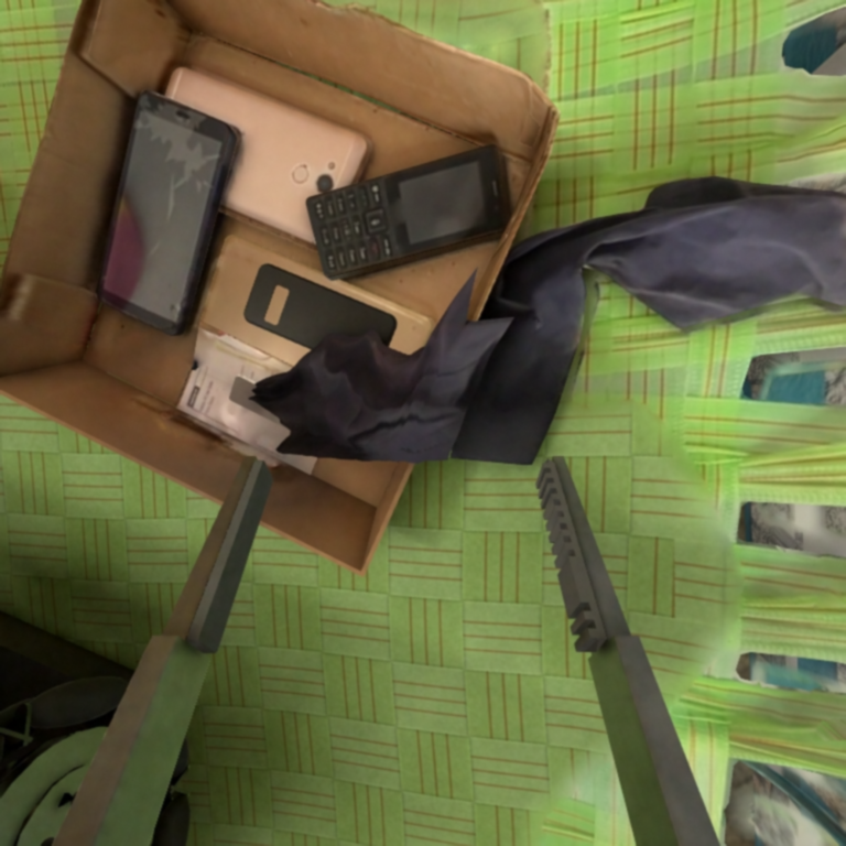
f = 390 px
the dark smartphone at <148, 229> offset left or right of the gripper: left: 200 millimetres
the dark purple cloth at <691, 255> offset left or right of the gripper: right: 155 millimetres
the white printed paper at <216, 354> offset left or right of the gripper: left: 155 millimetres
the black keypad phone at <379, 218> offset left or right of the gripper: left: 24 millimetres
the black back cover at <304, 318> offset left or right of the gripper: left: 82 millimetres
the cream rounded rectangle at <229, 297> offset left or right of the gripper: left: 142 millimetres
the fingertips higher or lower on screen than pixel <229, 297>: lower
